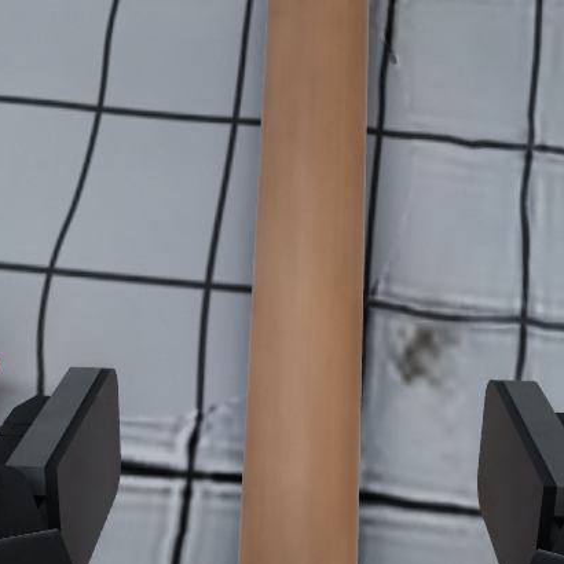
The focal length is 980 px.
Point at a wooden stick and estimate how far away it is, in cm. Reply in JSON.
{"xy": [317, 326], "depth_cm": 21.7}
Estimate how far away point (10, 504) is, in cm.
11.0
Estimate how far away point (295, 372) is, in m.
0.215
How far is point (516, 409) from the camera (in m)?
0.138
